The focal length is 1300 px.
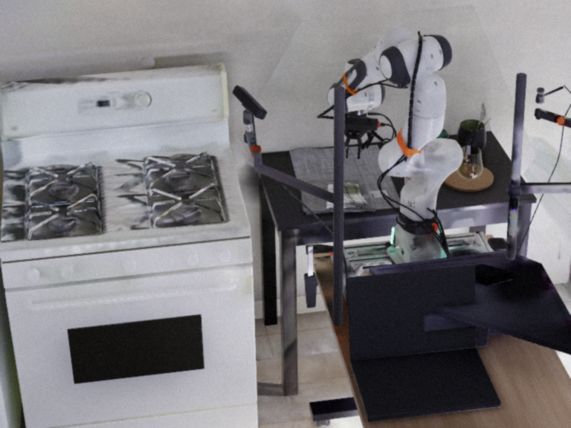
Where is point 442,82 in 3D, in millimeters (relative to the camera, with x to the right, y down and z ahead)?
(450, -377, 3724)

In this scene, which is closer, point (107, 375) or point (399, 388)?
point (399, 388)

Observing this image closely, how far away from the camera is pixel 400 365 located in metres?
3.662

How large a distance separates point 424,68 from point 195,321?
108.2 cm

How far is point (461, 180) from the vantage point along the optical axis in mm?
4525

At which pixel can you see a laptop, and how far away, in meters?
[395, 384], 3.593 meters

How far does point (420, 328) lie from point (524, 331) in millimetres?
297

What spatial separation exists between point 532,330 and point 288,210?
1104 millimetres

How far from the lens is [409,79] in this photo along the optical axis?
12.198ft

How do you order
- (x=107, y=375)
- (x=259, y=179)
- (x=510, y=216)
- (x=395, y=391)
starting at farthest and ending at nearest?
1. (x=259, y=179)
2. (x=107, y=375)
3. (x=510, y=216)
4. (x=395, y=391)

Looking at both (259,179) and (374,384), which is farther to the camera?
(259,179)

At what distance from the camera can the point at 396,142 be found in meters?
3.870

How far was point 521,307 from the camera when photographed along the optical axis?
3.672 m

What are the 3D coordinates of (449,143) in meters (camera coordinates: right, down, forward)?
(0.494, -0.214, 3.904)

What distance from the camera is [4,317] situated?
433.9 cm

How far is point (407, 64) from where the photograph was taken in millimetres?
3702

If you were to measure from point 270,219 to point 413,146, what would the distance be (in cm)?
109.7

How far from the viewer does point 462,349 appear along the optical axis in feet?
12.209
